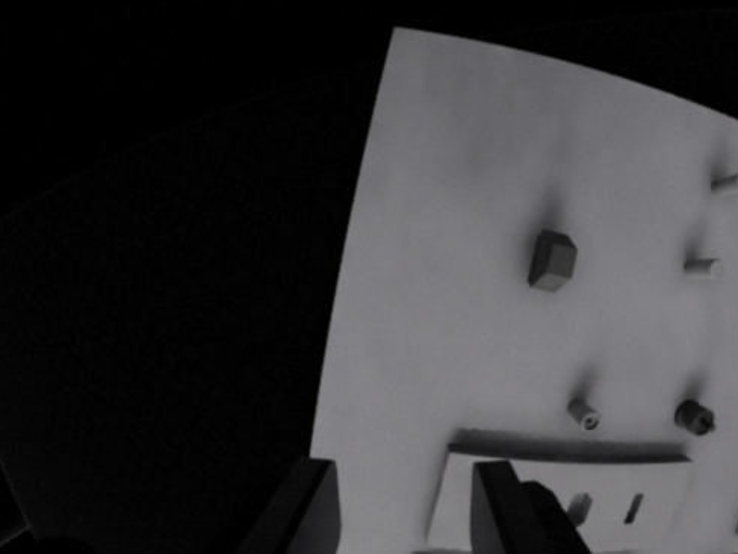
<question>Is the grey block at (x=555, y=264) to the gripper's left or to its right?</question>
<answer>Right, no doubt.</answer>
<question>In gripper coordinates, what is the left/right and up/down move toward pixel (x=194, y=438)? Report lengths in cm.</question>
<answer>You'd move 9.9cm to the left and 3.3cm down.</answer>
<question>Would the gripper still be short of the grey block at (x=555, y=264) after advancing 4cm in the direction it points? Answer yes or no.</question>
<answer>Yes.</answer>
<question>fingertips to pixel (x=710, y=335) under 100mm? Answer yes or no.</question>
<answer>No.</answer>
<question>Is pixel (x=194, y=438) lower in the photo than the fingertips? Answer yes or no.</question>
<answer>No.</answer>
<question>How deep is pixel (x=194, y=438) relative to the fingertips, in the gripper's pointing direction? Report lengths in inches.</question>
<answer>3.5in or so.</answer>
